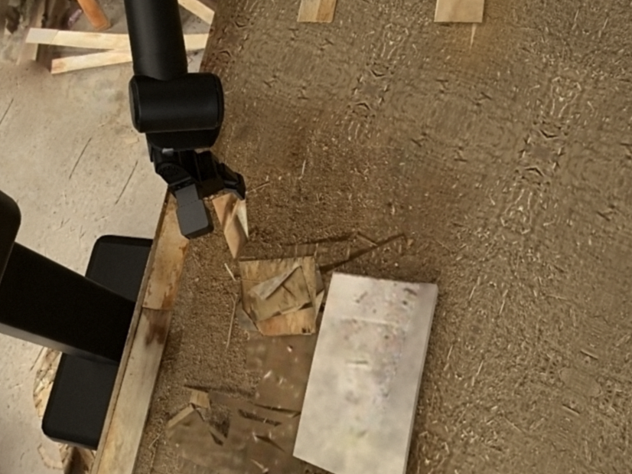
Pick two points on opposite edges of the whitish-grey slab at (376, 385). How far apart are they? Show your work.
True span ≈ 17.5 cm
Opposite edges: (309, 373), (418, 393)
Span in the image = √((418 − 309)² + (393 − 373)²) = 111 px
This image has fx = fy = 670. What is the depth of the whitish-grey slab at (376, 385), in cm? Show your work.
Distance from the camera = focal length × true span / span in the image = 670 × 17.5 / 111 = 105.6 cm
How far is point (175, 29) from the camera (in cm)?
92.2
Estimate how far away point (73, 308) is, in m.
1.40
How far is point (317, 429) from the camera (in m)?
1.04
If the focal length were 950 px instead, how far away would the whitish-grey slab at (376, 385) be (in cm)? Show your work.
Distance from the camera = focal length × true span / span in the image = 950 × 17.5 / 111 = 149.8 cm
